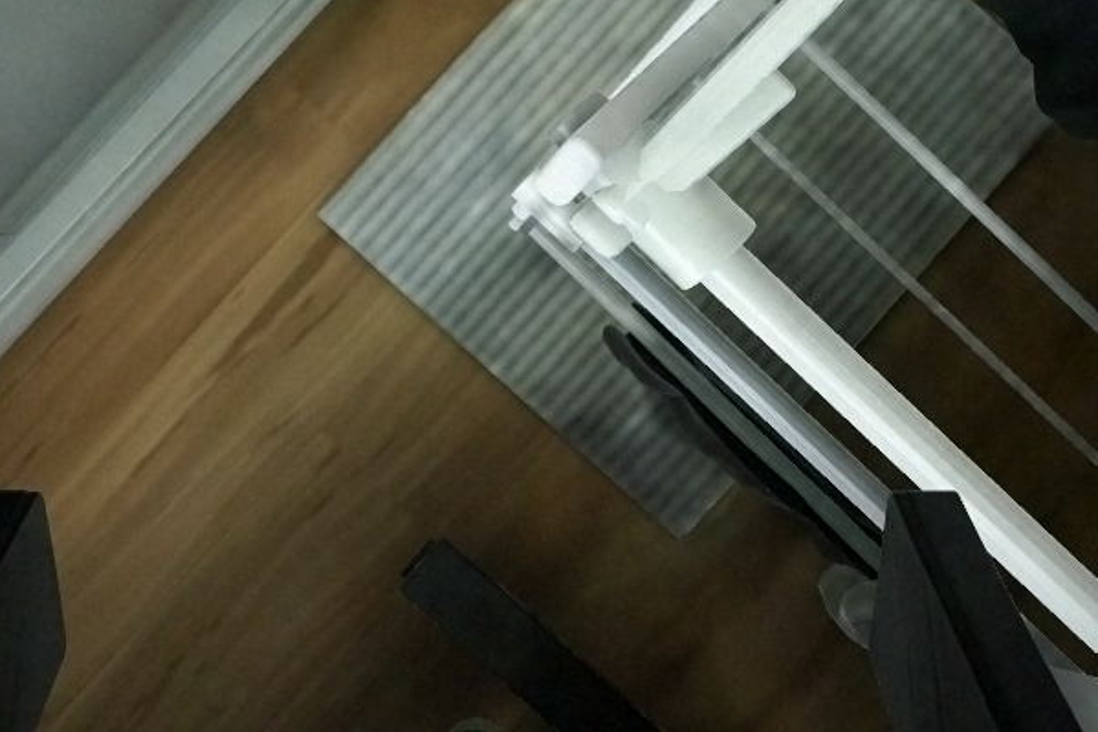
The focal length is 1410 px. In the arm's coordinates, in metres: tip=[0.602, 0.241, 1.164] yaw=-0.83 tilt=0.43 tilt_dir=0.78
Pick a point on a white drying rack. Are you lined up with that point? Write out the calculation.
White drying rack: pixel (686, 213)
Going straight down, the gripper lands at: (524, 306)
Error right in the picture ≈ 0.039 m
Error up in the picture ≈ 0.038 m
Picture right, in the arm's axes = (cos(yaw), sin(yaw)) = (cos(-0.83), sin(-0.83)) = (0.675, -0.738)
Picture up, in the arm's axes = (-sin(yaw), cos(yaw)) = (0.738, 0.675)
Move = error right * picture right + error up * picture up = 0.039 * (0.675, -0.738) + 0.038 * (0.738, 0.675) = (0.054, -0.003) m
New position = tip + move = (0.602, 0.241) + (0.054, -0.003) = (0.656, 0.238) m
Length of the move = sqrt(0.054^2 + (-0.003)^2) = 0.054 m
Lined up (within 0.02 m)? 0.054 >= 0.02, so no
